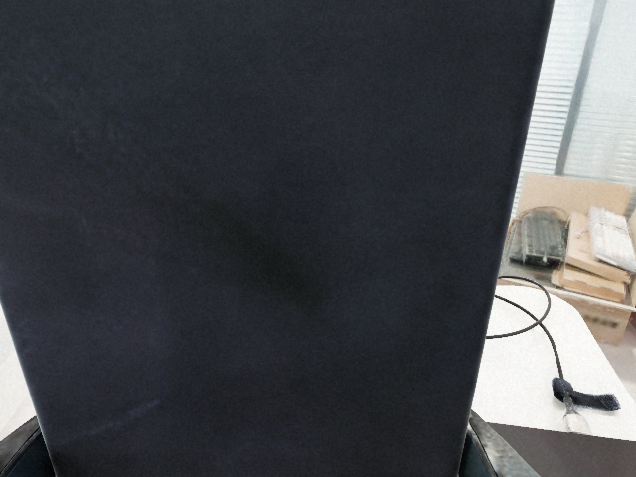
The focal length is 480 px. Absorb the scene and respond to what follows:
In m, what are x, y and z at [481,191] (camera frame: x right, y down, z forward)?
(0.023, -0.007, 0.068)

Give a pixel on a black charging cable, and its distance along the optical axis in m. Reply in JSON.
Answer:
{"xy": [552, 341], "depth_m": 0.396}

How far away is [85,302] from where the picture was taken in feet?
0.248

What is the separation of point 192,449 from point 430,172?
0.067 metres

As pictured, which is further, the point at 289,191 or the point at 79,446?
the point at 79,446

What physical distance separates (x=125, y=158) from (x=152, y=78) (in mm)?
12

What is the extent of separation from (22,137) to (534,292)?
0.503 metres

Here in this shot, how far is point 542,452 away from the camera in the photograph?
11.50 inches

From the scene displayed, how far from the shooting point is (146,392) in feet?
0.274

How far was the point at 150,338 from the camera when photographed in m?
0.078

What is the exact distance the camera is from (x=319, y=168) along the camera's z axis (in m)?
0.066

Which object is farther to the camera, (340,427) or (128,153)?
(340,427)

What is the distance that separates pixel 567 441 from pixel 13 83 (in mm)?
342

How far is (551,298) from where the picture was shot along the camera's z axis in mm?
479

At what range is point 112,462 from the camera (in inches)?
3.58

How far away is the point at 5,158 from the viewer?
0.065m

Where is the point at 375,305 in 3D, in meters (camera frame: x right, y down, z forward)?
(0.009, 0.011, 0.076)
